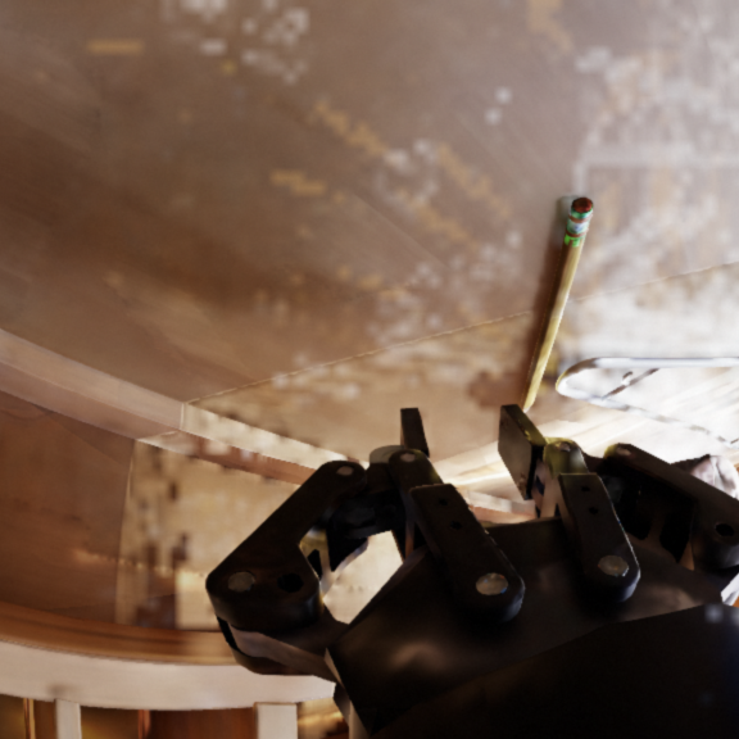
distance left right from fingers to the yellow pencil @ (558,289)?
Answer:
Right 4.3 cm
to reach the surface at (230,309) the gripper should move how much each direction in its frame
Answer:
Left 9.7 cm, up 4.3 cm and forward 2.9 cm
How far is the surface at (468,381) from the end effector fingertips?
Answer:
8.2 cm
What horizontal-and-vertical displacement aligns the gripper with the surface at (529,327)?
Answer:
Right 4.2 cm and up 3.1 cm
